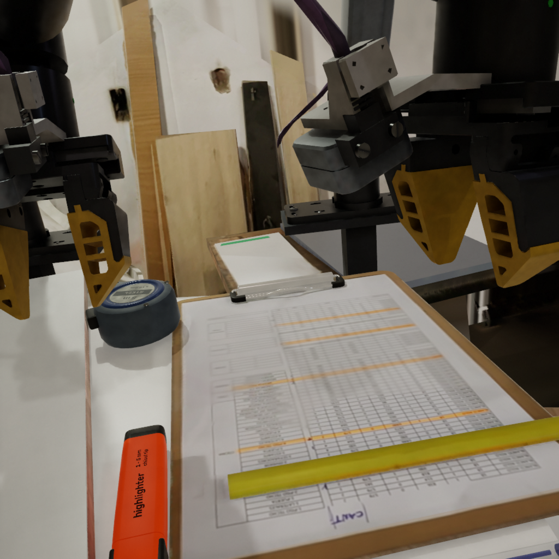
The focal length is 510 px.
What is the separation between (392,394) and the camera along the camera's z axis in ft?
1.121

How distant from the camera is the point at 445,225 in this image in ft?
0.977

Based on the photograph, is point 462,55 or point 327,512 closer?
point 462,55

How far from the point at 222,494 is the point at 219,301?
251mm

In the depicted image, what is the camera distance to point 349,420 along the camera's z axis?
0.321 metres

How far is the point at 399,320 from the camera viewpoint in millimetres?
437

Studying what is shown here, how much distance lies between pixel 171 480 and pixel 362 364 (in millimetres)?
160

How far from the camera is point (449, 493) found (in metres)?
0.262

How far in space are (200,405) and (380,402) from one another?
12.0 cm

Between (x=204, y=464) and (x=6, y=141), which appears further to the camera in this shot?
(x=204, y=464)

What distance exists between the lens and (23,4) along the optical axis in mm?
243

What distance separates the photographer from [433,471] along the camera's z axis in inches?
10.88

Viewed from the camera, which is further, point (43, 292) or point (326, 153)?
point (43, 292)

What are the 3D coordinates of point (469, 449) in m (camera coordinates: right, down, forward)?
(0.106, 0.095, 0.285)

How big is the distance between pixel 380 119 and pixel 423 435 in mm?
189

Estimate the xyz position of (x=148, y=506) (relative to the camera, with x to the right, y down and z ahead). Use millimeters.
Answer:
(-65, 112, 252)

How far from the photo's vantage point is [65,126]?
30.6 cm
